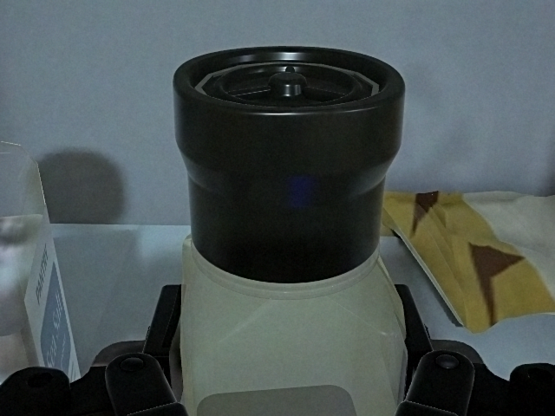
Depth of the surface at column 337, row 211 from the viewer?
138 mm
How much distance separates the camera from the surface at column 413, row 249?
375 mm
quick q: the surface at column 392, row 83 under 200 mm from the cam? Return a boolean.
true
If I'm looking through this camera, how far away is the surface at column 414, row 232?
377 mm
I want to know how far the surface at column 44, row 391 is from the surface at column 413, row 249.
273 mm
Tell me the distance from the camera to the surface at column 264, row 182.
130 mm
Say the depth of the surface at column 44, row 391.
133 mm
Depth of the surface at column 488, row 252 from the viewer?
351 mm
